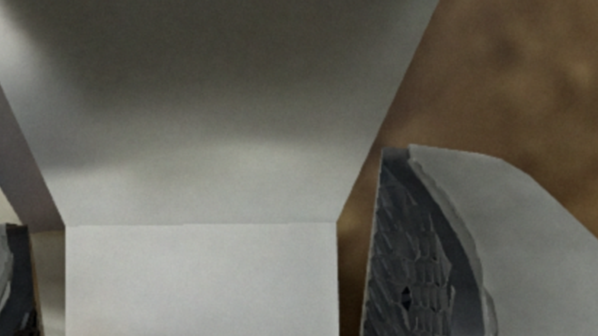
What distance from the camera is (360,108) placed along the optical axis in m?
0.123

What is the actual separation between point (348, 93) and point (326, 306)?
0.027 meters

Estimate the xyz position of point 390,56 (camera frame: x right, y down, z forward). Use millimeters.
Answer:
(10, -13, 130)

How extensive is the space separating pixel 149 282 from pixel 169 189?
1.0cm

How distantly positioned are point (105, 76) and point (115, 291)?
0.095 ft

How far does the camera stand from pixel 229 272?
109 mm

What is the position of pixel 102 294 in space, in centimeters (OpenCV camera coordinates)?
(-1.9, 1.2, 10.7)

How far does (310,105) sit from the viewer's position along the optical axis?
0.403 ft

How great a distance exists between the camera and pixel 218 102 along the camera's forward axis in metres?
0.123

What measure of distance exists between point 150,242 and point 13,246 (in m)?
0.017

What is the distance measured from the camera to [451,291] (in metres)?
0.090

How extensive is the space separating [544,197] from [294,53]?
0.138 ft

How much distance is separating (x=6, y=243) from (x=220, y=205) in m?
0.024

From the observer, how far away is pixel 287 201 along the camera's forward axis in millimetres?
112

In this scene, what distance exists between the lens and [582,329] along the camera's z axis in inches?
3.43

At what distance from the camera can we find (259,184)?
0.114 meters

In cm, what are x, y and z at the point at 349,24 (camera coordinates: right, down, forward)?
(0.6, -1.7, 13.4)

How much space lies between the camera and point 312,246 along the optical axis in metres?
0.110
